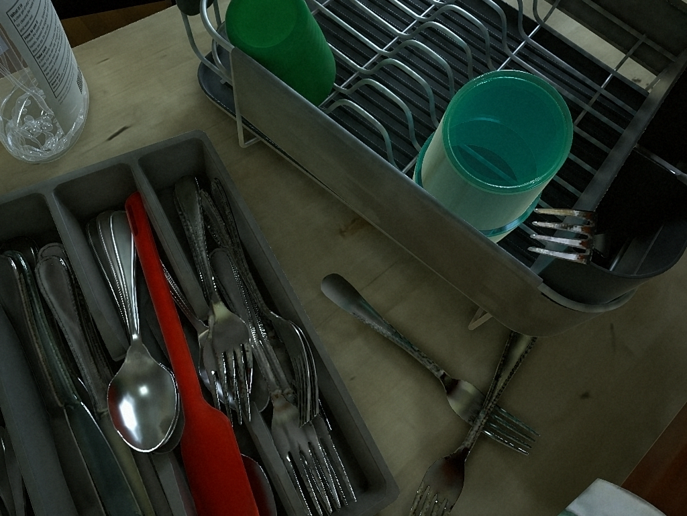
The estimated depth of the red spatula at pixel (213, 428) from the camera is 31.1cm.
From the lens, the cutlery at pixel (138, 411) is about 32.2cm away.
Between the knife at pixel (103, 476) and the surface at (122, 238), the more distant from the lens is the surface at (122, 238).
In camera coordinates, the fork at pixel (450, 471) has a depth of 36.2cm.
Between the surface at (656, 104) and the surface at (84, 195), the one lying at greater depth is the surface at (84, 195).
